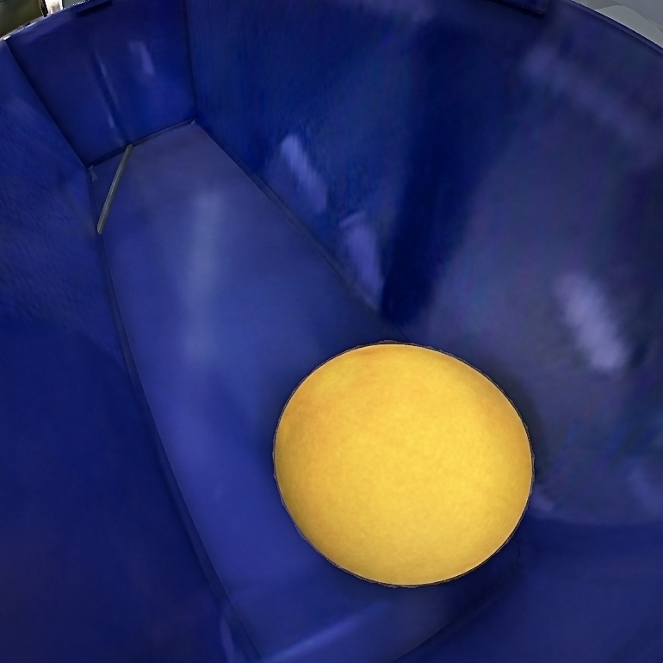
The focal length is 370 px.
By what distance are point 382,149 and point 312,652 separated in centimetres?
16.2

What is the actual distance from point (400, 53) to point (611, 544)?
149 millimetres

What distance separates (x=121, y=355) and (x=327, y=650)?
0.447 feet

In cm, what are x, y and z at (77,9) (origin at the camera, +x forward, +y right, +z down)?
(12.4, -15.0, -20.7)

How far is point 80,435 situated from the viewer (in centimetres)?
7.4

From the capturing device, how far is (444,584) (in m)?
0.098

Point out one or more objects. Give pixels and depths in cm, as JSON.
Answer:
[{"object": "yellow ball", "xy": [444, 478], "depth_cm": 6.0}]

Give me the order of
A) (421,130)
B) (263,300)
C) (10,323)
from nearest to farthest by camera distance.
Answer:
(10,323)
(421,130)
(263,300)

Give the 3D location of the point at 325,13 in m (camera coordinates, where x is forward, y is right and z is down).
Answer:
(0.089, 0.001, -0.105)

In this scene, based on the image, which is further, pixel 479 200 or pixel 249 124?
pixel 249 124

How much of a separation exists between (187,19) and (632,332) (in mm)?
291

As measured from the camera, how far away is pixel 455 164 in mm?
85

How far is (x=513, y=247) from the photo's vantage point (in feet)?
0.268

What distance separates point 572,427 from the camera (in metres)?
0.081

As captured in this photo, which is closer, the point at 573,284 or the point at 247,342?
the point at 573,284

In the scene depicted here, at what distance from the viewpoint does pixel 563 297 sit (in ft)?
0.243

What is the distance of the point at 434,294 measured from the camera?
0.384 ft

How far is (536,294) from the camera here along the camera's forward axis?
0.081m
